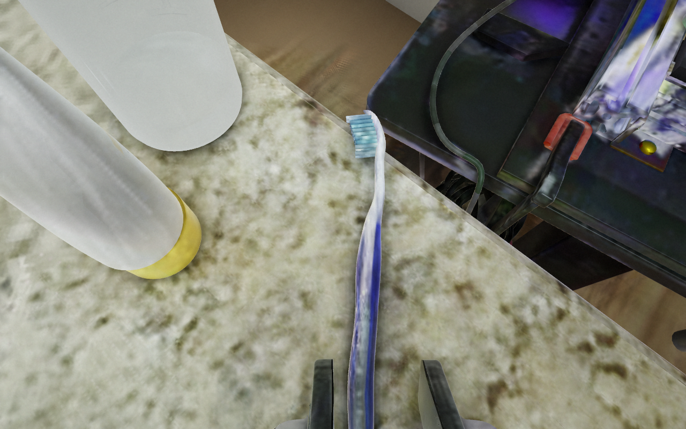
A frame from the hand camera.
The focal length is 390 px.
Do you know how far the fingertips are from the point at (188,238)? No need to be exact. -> Roughly 4 inches
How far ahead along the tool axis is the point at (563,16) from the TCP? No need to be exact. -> Roughly 12 inches
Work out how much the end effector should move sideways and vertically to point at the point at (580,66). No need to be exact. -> Right: 8 inches and up: 5 inches
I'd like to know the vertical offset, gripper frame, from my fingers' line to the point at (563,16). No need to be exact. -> Up: 7 inches
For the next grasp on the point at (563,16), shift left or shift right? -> Right
